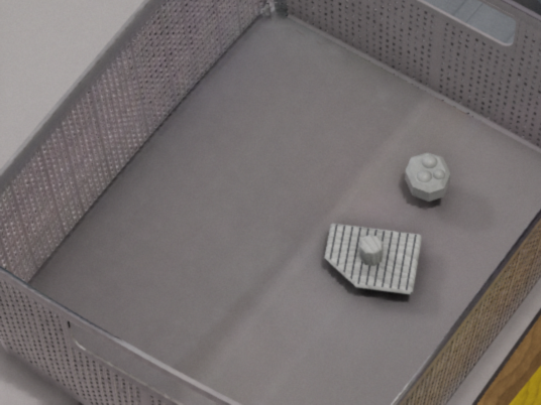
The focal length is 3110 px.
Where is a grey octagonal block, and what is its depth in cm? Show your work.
Location: (421, 177)
Edge pixels: (405, 168), (449, 184)
Size in the image = sqrt((449 - 405)^2 + (184 - 168)^2) = 47 px
Physical size: about 2.9 cm
Depth = focal length * physical size / size in the image = 3110 * 2.9 / 47 = 191.9 cm
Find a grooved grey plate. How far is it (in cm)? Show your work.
Location: (381, 266)
Edge pixels: (325, 252), (417, 264)
Size in the image = sqrt((417 - 325)^2 + (264 - 252)^2) = 93 px
Physical size: about 5.8 cm
Depth = focal length * physical size / size in the image = 3110 * 5.8 / 93 = 194.0 cm
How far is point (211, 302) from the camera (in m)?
1.936
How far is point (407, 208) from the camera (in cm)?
197.6
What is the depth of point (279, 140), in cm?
200.4
